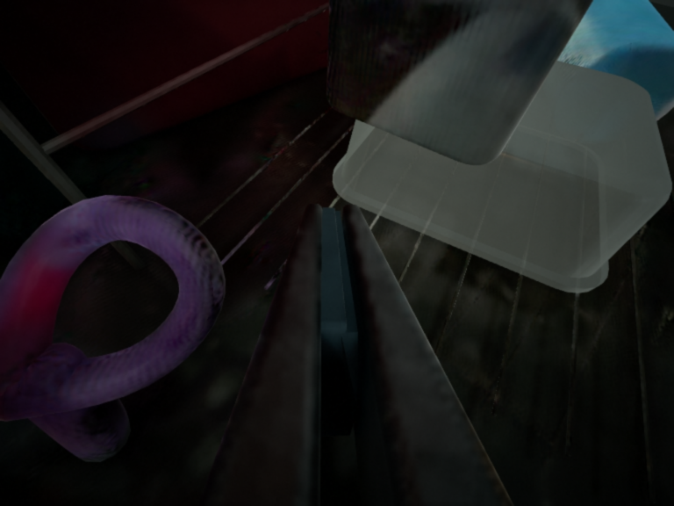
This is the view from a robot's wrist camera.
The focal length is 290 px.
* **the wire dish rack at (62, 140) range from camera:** 110 mm.
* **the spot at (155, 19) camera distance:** 195 mm.
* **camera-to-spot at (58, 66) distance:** 175 mm.
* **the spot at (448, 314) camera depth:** 146 mm.
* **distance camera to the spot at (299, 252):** 48 mm.
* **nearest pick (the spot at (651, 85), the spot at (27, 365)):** The spot at (27, 365).
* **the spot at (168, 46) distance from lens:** 209 mm.
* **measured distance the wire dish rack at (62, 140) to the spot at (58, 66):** 115 mm.
